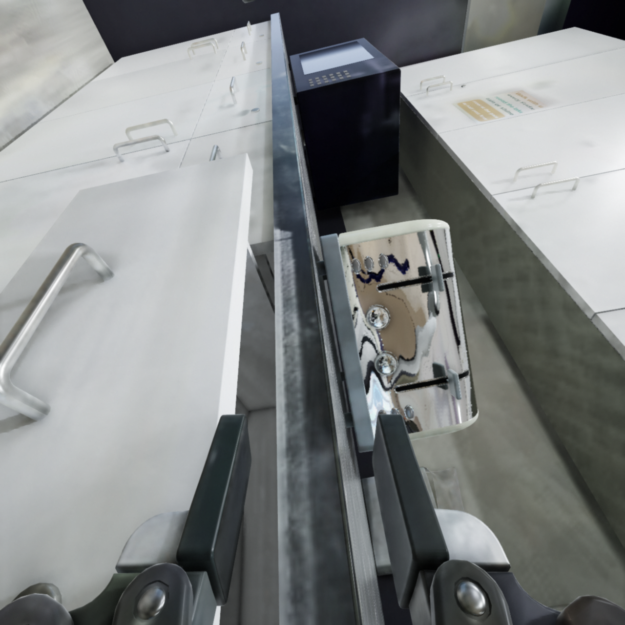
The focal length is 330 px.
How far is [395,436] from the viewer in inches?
3.38

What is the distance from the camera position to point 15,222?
55.0 centimetres

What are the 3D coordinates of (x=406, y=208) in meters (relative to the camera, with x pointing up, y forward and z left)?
(0.443, 1.383, -0.397)

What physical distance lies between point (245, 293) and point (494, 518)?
2.231ft

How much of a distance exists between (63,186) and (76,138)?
29.3 centimetres

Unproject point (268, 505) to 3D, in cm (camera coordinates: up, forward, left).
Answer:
(-31.2, 52.7, 7.1)

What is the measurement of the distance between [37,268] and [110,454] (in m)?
0.18

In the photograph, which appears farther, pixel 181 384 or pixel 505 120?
pixel 505 120

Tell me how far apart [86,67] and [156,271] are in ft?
5.73

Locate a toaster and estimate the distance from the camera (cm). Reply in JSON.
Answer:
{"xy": [395, 341], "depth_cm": 38.4}

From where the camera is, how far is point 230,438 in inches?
3.37

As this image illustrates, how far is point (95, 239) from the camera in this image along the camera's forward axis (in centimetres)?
25.3

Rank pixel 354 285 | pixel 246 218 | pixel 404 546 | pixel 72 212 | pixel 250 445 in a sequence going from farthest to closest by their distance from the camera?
pixel 250 445
pixel 354 285
pixel 72 212
pixel 246 218
pixel 404 546

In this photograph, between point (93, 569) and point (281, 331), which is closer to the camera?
point (93, 569)

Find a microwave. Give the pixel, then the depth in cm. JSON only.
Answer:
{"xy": [355, 86], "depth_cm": 102.8}

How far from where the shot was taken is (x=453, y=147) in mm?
1019

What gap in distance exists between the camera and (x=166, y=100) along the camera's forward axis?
893 millimetres

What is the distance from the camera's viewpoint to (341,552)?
0.562 feet

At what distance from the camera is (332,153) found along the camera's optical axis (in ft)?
3.85
